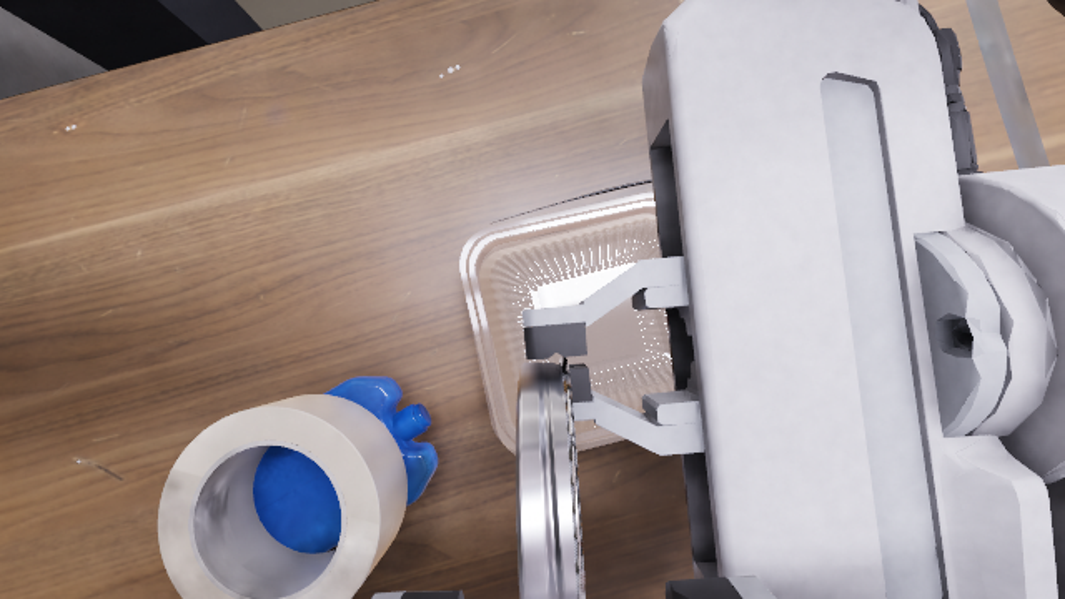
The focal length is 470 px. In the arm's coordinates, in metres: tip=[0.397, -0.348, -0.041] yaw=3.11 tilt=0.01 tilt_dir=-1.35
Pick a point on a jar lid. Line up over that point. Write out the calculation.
Jar lid: at (539, 473)
Where the gripper would land: (562, 575)
Error right in the image ≈ -0.004 m
Error up in the image ≈ 0.020 m
Image right, in the arm's axes = (cos(yaw), sin(yaw)) = (cos(3.11), sin(3.11)) = (-1.000, 0.032)
Image up, in the arm's axes = (-sin(yaw), cos(yaw)) = (-0.032, -1.000)
Move = error right × image right + error up × image up = -0.004 × (-1.000, 0.032) + 0.020 × (-0.032, -1.000) = (0.003, -0.020) m
Target = tip + move = (0.397, -0.348) + (0.003, -0.020) = (0.400, -0.368) m
Length of the move = √(0.003² + (-0.020)²) = 0.02022 m
Lined up before the move (within 0.02 m)? 0.02022 ≥ 0.02, so no
